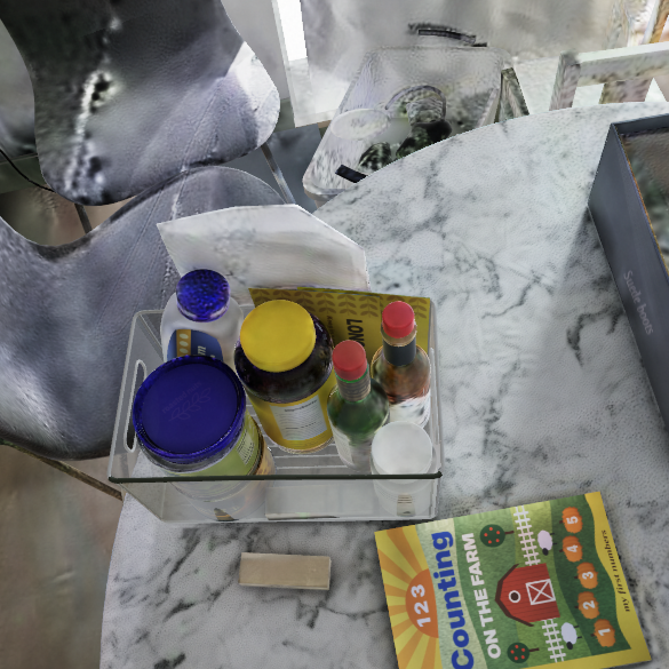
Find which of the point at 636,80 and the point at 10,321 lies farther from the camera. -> The point at 636,80
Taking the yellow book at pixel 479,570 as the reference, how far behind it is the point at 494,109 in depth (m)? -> About 1.128 m
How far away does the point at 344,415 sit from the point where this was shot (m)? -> About 0.561 m
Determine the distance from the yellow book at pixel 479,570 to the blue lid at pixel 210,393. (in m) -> About 0.260 m
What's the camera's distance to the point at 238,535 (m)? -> About 0.642 m
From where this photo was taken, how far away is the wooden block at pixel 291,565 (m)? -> About 0.610 m
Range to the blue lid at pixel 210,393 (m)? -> About 0.564 m
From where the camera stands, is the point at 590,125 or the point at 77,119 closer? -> The point at 590,125
